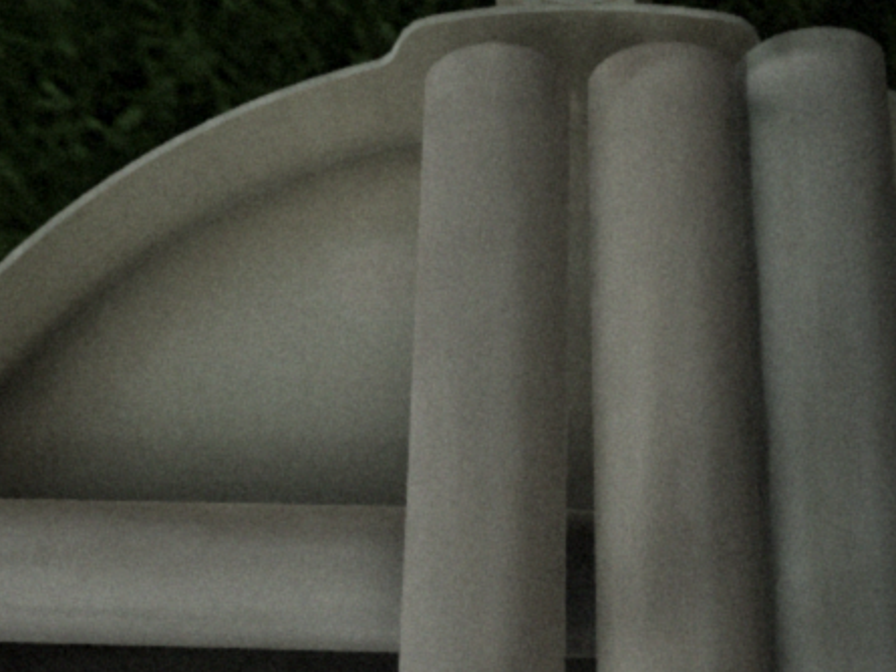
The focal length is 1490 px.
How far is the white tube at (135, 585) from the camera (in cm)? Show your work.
Real size ~ 2.9 cm
Opposite edges: (134, 645), (137, 501)
Apparent size = sqrt((137 - 134)**2 + (645 - 501)**2) = 144 px
Distance = focal length * real size / apparent size = 1490 * 2.9 / 144 = 30.0 cm
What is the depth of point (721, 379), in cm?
26.7
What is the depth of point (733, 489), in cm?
26.1
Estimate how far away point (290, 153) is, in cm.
34.1
